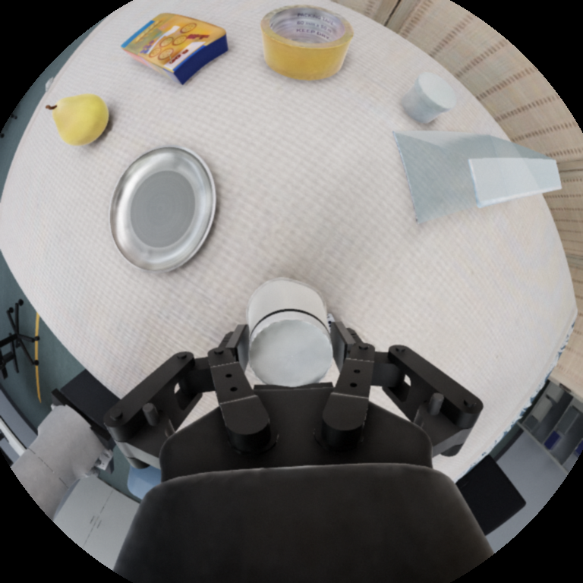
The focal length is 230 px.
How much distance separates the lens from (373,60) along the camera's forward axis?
0.168 m

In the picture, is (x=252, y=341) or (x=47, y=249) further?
(x=47, y=249)

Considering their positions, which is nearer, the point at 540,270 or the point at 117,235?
the point at 117,235

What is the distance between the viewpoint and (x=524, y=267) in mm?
235

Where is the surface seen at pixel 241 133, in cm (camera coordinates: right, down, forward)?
(-5.2, -16.3, 19.4)

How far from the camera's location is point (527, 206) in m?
0.211

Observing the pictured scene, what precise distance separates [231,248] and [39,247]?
0.361m

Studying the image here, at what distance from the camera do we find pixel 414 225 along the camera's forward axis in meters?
0.220

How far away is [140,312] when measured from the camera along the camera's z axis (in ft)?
0.771

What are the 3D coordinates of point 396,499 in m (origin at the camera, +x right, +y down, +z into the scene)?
(0.013, 0.026, 0.018)

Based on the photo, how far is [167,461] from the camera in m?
0.044

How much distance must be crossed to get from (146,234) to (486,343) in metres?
0.493

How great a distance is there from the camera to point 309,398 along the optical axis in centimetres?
7.5

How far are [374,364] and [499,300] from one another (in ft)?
1.014

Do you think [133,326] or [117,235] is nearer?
[117,235]

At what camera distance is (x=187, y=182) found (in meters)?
0.202

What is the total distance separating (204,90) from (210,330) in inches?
11.09
